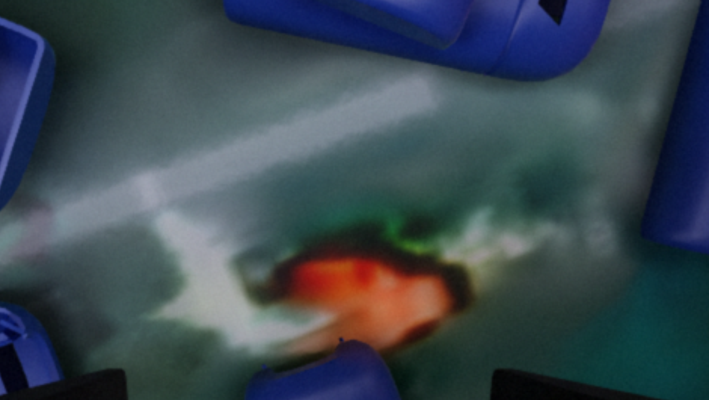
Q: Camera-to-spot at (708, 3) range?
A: It's 166 mm away.
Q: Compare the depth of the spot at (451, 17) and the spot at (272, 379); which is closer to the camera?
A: The spot at (451, 17) is nearer the lens.
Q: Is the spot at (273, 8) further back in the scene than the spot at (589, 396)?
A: yes
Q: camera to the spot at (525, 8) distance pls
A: I'd estimate 148 mm.
